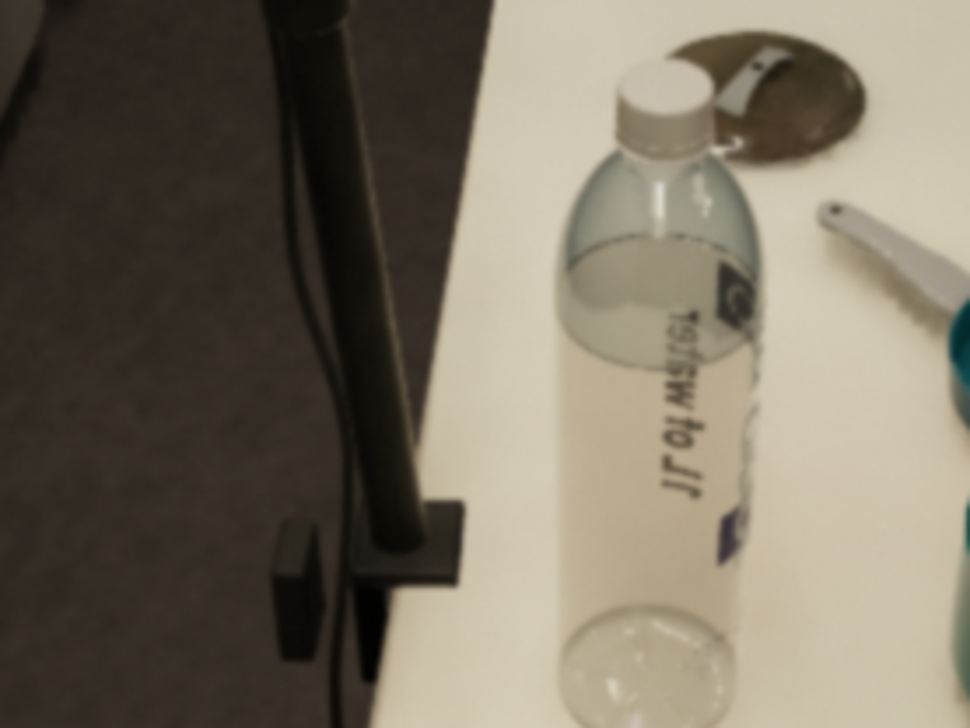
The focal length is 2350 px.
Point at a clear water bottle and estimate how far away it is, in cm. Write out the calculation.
Location: (628, 411)
Endpoints: (553, 441), (755, 441)
Size in pixels = 755 - 553 = 202 px
Physical size ≈ 7.1 cm
Distance from the camera = focal length * physical size / size in pixels = 2350 * 7.1 / 202 = 82.6 cm
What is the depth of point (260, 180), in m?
2.425
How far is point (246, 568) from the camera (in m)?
2.010
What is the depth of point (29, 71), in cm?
256.6
